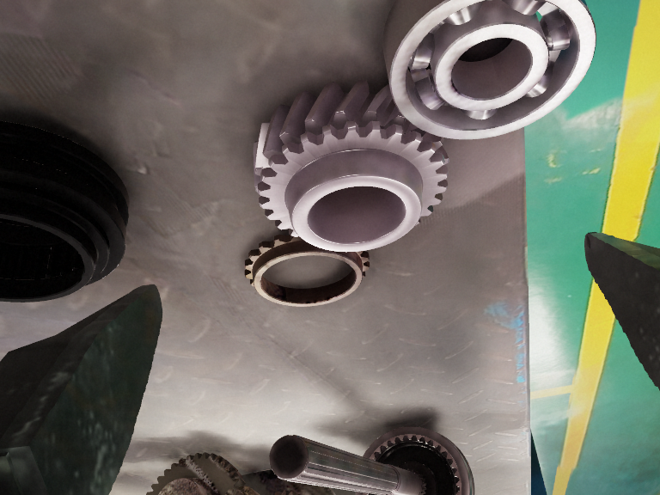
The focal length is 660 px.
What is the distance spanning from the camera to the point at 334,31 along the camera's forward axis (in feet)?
0.561

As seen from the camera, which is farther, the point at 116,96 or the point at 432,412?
the point at 432,412

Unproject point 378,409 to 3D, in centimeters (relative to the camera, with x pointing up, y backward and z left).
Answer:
(-10.5, -42.6, -3.2)

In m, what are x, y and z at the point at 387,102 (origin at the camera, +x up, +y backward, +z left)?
(0.041, -0.185, -0.016)

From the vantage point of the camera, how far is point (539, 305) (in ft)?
6.487

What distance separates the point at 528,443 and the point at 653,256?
18.16 inches

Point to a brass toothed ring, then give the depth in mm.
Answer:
(253,265), 258 mm

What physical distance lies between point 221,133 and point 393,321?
0.152m

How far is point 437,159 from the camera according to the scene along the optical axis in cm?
18.9

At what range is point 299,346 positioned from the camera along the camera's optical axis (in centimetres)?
33.4

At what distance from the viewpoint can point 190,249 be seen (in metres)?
0.251

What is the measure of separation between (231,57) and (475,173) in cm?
9.5

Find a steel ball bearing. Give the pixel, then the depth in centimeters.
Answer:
(566, 47), 16.5 centimeters

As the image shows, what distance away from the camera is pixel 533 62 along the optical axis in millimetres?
164

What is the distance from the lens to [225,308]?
293 millimetres

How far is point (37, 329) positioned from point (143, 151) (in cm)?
13.4

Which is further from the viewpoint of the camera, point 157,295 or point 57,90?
point 57,90

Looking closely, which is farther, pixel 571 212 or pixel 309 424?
pixel 571 212

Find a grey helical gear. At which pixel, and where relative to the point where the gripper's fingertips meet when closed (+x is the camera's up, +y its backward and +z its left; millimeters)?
(372,180), offset (21, -39, -3)

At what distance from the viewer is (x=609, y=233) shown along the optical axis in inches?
65.34
